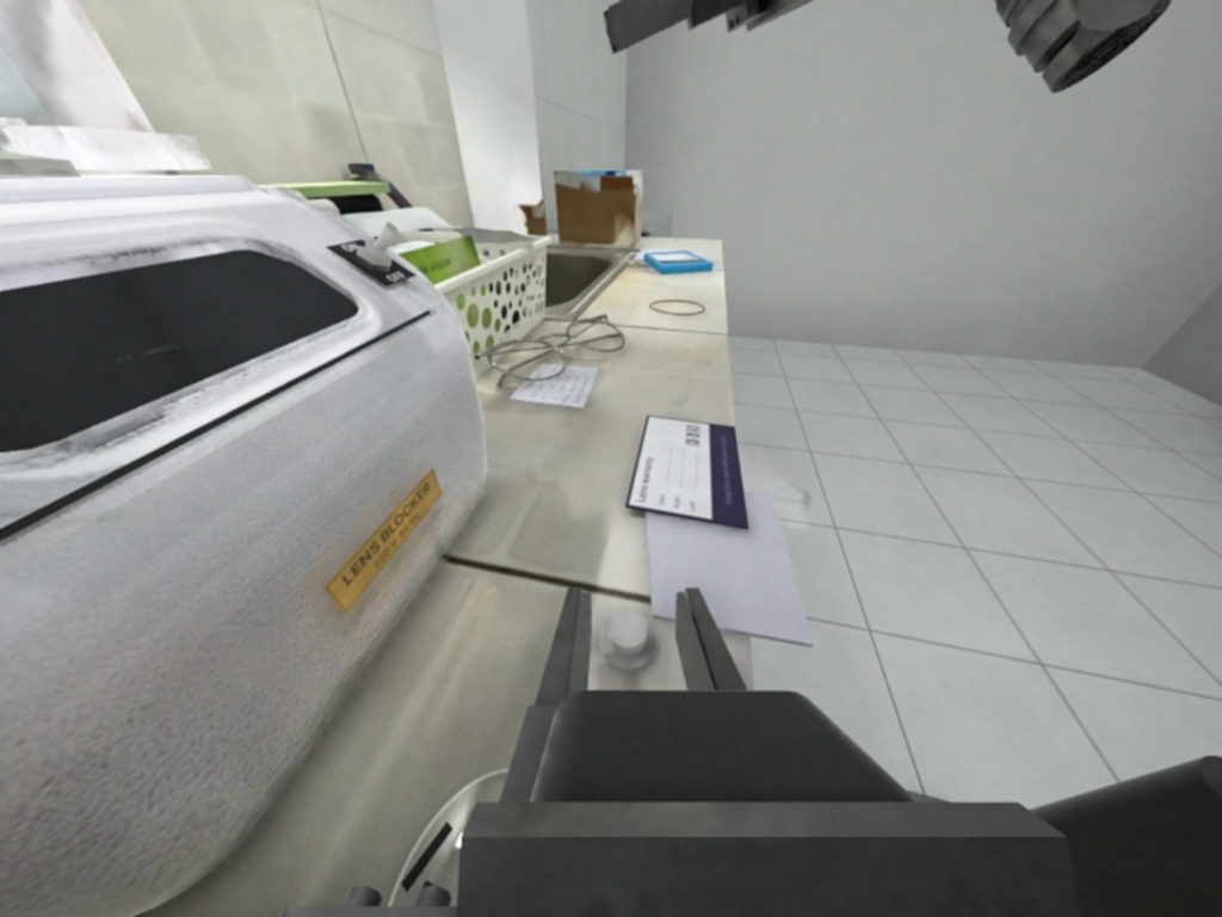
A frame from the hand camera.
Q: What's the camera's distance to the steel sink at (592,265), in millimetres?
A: Approximately 741 mm.
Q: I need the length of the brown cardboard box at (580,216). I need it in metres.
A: My estimate is 0.179 m.
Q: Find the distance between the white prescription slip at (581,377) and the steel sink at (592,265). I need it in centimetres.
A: Close to 55.4 cm.
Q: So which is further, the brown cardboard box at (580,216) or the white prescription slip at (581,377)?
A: It's the brown cardboard box.
